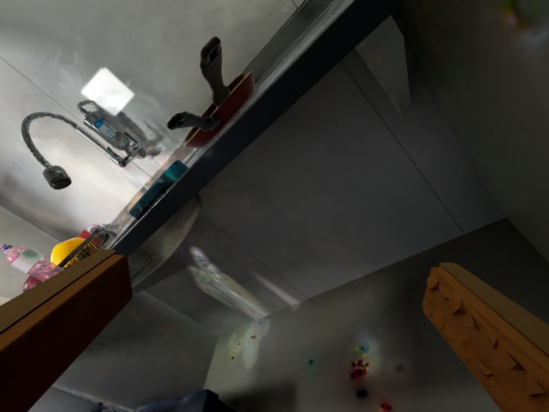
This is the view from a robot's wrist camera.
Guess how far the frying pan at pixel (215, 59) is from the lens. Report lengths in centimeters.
40.7
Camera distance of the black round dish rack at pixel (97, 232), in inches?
41.3
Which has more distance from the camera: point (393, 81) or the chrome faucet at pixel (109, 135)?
chrome faucet at pixel (109, 135)
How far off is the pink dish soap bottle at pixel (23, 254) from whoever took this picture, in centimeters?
75.6
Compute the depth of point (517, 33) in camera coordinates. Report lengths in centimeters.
20.4
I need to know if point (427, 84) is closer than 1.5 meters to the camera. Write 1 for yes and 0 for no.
1
